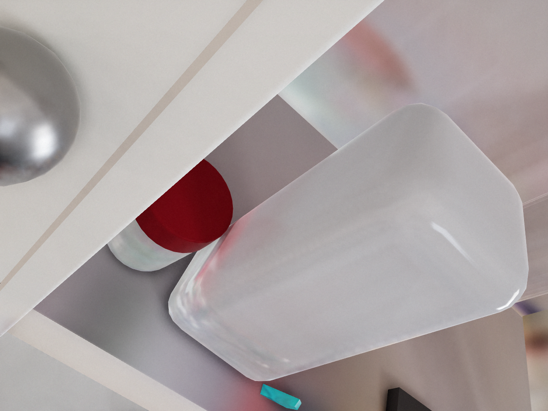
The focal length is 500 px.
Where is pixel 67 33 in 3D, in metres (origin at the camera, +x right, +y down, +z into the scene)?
(-0.032, -0.027, 0.077)

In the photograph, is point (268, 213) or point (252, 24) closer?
point (252, 24)

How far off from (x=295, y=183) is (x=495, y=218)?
77 millimetres

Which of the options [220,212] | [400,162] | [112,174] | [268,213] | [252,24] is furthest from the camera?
[220,212]

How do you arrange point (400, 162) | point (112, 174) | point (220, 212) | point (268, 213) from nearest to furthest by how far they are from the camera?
point (112, 174) → point (400, 162) → point (268, 213) → point (220, 212)

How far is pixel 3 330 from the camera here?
0.174 m

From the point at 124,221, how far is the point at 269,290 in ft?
0.286

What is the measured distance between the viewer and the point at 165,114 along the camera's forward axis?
84mm

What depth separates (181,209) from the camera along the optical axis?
21.0 centimetres

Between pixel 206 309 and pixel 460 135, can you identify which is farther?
pixel 206 309

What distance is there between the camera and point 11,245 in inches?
5.10

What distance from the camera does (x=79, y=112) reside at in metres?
0.079

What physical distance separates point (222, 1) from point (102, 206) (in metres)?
0.057

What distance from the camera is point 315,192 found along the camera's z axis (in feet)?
0.589

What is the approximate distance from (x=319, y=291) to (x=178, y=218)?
6.9 centimetres

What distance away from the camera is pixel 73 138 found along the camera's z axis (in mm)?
77

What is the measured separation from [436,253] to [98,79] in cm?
10.6

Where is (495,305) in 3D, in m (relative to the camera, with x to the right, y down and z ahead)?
(0.070, 0.032, 0.157)

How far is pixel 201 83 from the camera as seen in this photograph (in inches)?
3.05

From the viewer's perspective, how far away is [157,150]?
0.091 m

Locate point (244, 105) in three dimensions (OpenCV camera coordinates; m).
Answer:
(-0.005, -0.016, 0.078)

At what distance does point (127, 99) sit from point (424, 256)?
0.100m

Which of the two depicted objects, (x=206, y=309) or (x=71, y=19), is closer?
(x=71, y=19)
